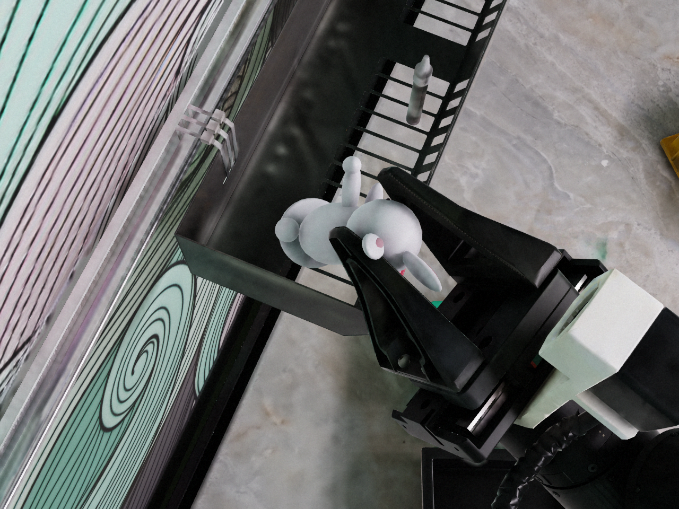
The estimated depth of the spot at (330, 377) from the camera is 0.786 metres.
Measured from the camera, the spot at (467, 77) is 0.516 metres away.
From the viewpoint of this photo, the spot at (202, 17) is 0.455 metres away.
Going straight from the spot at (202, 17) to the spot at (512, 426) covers 0.276 metres.
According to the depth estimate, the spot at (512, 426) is 0.348 metres from the camera.
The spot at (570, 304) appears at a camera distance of 0.336 metres.
